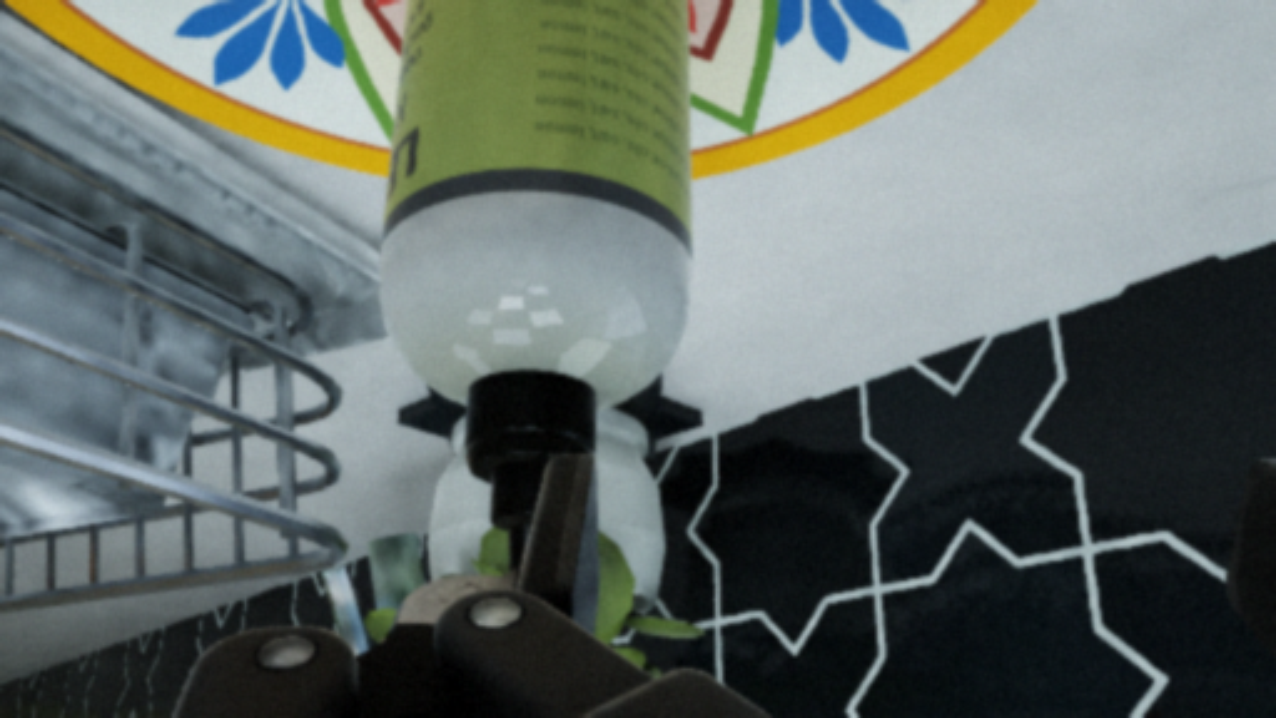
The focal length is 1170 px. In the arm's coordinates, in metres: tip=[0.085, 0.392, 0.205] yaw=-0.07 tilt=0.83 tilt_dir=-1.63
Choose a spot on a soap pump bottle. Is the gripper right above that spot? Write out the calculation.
Soap pump bottle: at (589, 258)
Spot straight below the gripper: above the picture
Error right in the picture ≈ -0.048 m
Error up in the picture ≈ -0.036 m
Picture right, in the arm's axes = (cos(yaw), sin(yaw)) = (cos(-0.07), sin(-0.07)) = (0.998, -0.070)
Picture up, in the arm's axes = (-sin(yaw), cos(yaw)) = (0.070, 0.998)
Move = error right × picture right + error up × picture up = -0.048 × (0.998, -0.070) + (-0.036) × (0.070, 0.998) = (-0.050, -0.033) m
Goal = tip + move = (0.085, 0.392) + (-0.050, -0.033) = (0.035, 0.359) m
Length of the move = √((-0.050)² + (-0.033)²) = 0.060 m
Lined up (within 0.02 m)? 0.060 ≥ 0.02, so no
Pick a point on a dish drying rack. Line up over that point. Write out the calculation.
Dish drying rack: at (225, 233)
Spot straight below the gripper: above the picture
Error right in the picture ≈ -0.199 m
Error up in the picture ≈ -0.222 m
Picture right, in the arm's axes = (cos(yaw), sin(yaw)) = (cos(-0.07), sin(-0.07)) = (0.998, -0.070)
Picture up, in the arm's axes = (-sin(yaw), cos(yaw)) = (0.070, 0.998)
Move = error right × picture right + error up × picture up = -0.199 × (0.998, -0.070) + (-0.222) × (0.070, 0.998) = (-0.214, -0.208) m
Goal = tip + move = (0.085, 0.392) + (-0.214, -0.208) = (-0.129, 0.184) m
Length of the move = √((-0.214)² + (-0.208)²) = 0.298 m
Lined up to begin with (within 0.02 m)? 0.298 ≥ 0.02, so no
